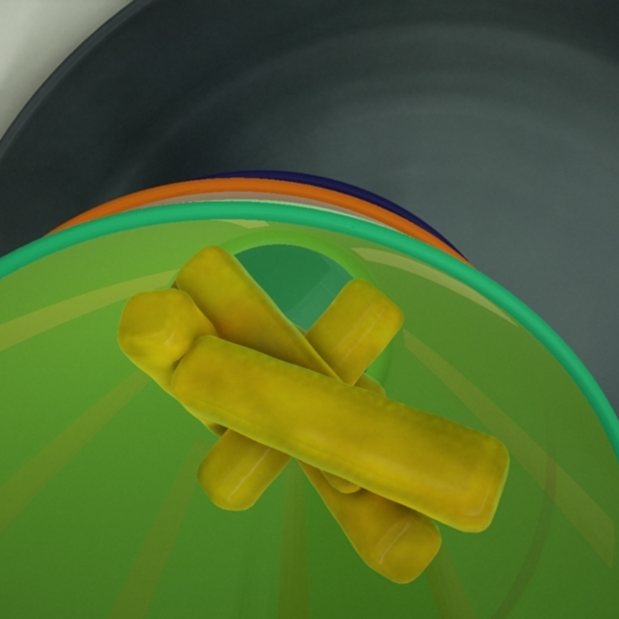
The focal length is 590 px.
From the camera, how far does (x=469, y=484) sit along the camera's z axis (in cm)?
7.0

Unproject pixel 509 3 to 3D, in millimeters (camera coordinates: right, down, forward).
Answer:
(47, -72, 137)

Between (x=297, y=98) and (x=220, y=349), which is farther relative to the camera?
(x=297, y=98)

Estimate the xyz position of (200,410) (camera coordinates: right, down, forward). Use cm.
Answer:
(-1.7, 1.5, 8.9)

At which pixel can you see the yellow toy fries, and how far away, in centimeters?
[151,341], 8.8 centimeters

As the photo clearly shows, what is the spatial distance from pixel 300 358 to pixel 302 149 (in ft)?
0.254

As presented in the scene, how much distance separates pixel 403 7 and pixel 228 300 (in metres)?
0.088

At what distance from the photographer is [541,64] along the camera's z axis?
0.484 feet

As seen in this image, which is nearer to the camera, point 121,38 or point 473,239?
point 121,38

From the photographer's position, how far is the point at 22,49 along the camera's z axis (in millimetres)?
153

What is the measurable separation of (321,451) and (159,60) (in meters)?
0.099

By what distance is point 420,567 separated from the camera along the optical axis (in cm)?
8.9

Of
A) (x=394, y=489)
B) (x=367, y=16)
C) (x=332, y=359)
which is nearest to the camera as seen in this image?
(x=394, y=489)

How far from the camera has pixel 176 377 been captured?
9.0 cm

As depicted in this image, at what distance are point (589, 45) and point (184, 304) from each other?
121 mm

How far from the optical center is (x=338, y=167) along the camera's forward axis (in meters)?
0.156

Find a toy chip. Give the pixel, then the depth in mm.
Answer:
(295, 421), 80 mm

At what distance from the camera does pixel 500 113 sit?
152 millimetres

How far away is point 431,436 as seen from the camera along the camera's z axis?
0.243 ft
